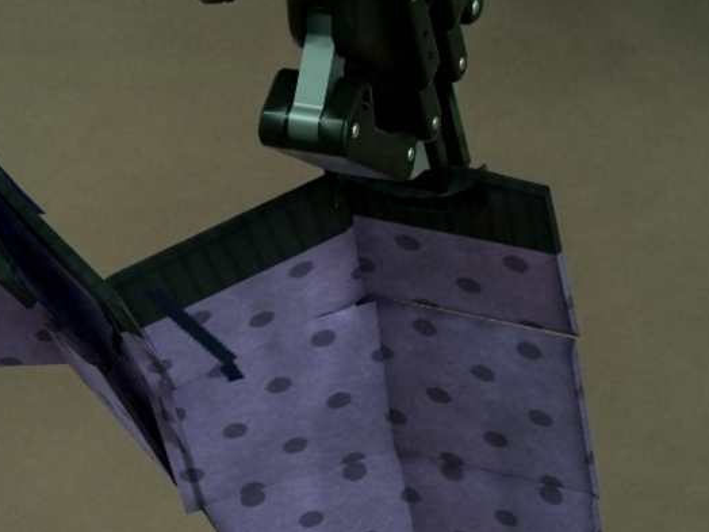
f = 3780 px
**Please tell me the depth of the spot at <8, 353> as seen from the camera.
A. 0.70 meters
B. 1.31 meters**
B. 1.31 meters

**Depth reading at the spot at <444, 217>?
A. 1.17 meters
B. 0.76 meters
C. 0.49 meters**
A. 1.17 meters

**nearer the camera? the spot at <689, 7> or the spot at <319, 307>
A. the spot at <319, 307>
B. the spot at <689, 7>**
A. the spot at <319, 307>

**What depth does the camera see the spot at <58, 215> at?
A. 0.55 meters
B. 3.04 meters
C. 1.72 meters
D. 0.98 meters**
C. 1.72 meters

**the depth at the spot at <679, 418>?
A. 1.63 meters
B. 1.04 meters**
A. 1.63 meters

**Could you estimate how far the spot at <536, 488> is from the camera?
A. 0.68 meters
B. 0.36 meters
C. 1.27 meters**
C. 1.27 meters

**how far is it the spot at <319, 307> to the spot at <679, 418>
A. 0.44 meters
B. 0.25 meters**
A. 0.44 meters

